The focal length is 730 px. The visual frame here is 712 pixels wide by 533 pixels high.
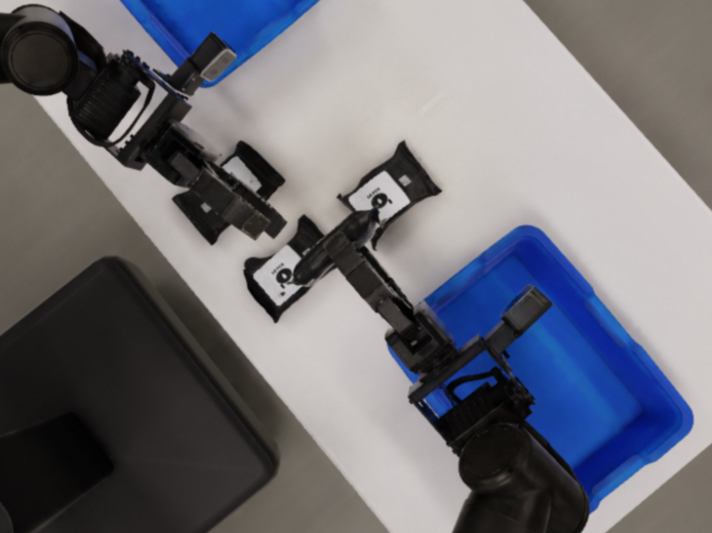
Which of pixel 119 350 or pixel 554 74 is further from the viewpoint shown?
pixel 119 350

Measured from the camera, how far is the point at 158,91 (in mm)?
984

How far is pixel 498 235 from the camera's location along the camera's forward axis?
98.8 centimetres

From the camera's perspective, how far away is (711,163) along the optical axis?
5.832ft

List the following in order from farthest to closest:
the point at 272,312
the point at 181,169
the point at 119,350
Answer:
the point at 119,350 > the point at 272,312 > the point at 181,169

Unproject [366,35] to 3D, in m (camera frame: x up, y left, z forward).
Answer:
(0.315, -0.014, 0.998)

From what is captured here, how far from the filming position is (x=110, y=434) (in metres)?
1.410

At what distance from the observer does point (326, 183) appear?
0.984m

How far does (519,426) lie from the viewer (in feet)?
2.258

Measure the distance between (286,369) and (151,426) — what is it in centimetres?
57.3

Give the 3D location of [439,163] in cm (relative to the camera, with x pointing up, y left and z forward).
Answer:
(13.8, -11.1, 99.1)

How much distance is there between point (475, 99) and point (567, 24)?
930 mm

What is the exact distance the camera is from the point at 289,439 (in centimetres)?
170.9

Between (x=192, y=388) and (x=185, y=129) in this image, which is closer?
(x=185, y=129)

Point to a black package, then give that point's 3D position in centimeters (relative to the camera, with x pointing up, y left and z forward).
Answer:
[364, 228], at (4.0, -0.8, 75.6)

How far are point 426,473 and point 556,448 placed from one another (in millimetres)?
172

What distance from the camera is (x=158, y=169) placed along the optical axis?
763 millimetres

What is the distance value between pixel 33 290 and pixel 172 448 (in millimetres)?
589
